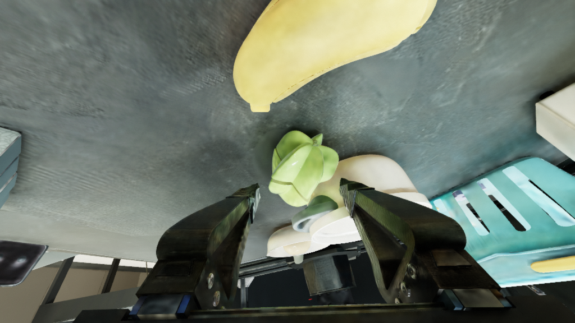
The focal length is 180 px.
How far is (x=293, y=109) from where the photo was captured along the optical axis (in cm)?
12.3

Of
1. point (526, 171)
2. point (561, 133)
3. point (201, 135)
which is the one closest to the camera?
point (201, 135)

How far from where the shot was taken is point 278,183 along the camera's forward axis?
13.3 centimetres

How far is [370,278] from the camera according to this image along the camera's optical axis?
0.626 m

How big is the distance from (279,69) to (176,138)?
0.097m

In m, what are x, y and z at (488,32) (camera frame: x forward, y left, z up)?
(0.102, -0.112, 0.072)

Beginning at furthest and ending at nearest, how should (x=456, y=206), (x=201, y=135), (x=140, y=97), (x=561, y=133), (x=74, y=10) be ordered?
(x=456, y=206)
(x=561, y=133)
(x=201, y=135)
(x=140, y=97)
(x=74, y=10)

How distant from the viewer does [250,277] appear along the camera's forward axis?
661 millimetres

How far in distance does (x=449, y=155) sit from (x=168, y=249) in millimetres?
272

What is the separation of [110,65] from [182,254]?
0.304ft

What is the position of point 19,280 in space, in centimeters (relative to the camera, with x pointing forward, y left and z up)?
(20.7, 30.3, -13.5)

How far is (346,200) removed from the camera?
0.130 meters

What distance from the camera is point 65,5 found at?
0.068 meters

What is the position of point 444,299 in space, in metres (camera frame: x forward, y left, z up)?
(0.058, -0.050, -0.044)

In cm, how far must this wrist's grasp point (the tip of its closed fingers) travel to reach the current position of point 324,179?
2.1

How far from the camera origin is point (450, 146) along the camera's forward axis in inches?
7.63

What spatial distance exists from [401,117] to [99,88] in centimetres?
19.4

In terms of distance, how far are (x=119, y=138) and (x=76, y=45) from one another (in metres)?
0.057

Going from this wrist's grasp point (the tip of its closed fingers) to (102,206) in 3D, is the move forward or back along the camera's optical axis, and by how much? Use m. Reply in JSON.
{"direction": "forward", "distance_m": 0.039}

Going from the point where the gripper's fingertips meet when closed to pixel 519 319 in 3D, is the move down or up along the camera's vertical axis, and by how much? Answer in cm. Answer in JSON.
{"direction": "down", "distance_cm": 2.2}

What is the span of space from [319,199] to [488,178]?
27.4 centimetres

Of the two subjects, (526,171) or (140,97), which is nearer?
(140,97)

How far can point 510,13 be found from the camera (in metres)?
0.096

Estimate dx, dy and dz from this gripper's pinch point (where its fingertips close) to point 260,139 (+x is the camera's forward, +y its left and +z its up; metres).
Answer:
(0.001, 0.030, 0.039)

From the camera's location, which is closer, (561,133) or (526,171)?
(561,133)

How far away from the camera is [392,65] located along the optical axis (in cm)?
10.9

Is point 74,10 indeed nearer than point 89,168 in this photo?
Yes
